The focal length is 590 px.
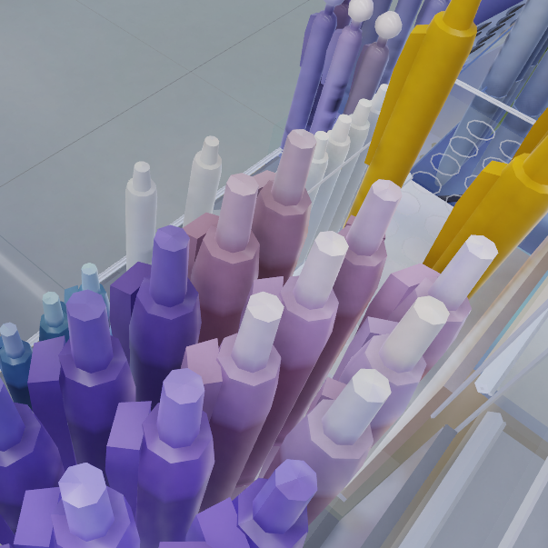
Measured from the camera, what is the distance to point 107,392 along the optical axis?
0.269ft

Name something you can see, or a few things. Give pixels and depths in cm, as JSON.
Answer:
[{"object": "grey-blue round topped pen", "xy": [506, 59], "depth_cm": 27.6}, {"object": "purple ballpoint pen", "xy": [254, 526], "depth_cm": 7.2}]

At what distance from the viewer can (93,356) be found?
3.04 inches

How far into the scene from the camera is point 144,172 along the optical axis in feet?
0.702

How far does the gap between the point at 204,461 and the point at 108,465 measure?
0.015 metres

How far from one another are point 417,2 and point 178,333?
0.328 m

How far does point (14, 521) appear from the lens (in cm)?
8.7

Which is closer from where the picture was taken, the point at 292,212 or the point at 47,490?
the point at 47,490

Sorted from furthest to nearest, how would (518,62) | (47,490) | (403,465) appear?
1. (518,62)
2. (403,465)
3. (47,490)

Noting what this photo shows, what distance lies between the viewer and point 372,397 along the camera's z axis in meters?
0.072

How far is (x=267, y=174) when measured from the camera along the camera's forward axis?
4.58 inches

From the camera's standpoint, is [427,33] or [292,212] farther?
[427,33]

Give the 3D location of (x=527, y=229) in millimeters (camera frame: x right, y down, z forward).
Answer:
(51, -9, 129)

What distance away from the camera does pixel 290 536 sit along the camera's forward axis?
2.84 inches

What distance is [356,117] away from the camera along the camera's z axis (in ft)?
0.875

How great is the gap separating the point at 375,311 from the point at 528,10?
20.4 cm

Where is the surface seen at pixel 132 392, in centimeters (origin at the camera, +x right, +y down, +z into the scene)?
(-2.2, 1.8, 8.9)

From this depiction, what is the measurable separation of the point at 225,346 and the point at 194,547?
29 mm
